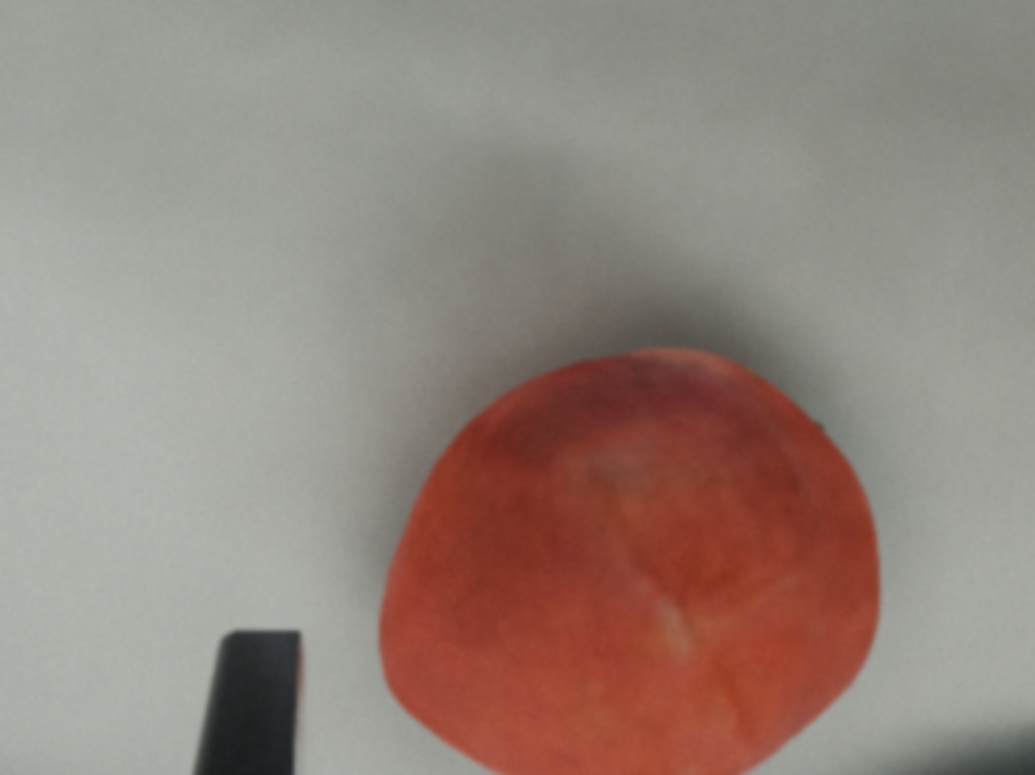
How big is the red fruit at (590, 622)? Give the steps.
Actual size: about 5.0 cm
Edges: (460, 753), (802, 411)
Size in the image = sqrt((802 - 460)^2 + (753 - 411)^2) = 484 px
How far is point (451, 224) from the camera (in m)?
0.22
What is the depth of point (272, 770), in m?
0.13
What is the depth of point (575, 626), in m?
0.18
